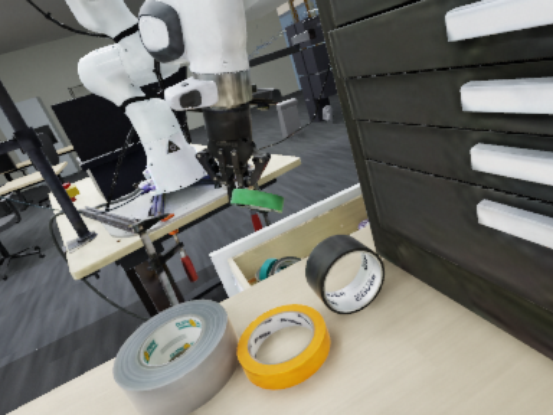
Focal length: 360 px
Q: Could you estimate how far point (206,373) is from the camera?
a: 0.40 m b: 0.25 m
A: a
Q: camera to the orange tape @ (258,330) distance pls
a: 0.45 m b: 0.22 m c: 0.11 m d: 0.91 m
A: a
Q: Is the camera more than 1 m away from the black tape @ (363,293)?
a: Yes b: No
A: b
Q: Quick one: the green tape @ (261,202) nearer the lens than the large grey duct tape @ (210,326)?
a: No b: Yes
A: a
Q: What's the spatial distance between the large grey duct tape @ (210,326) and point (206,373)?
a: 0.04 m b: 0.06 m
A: b
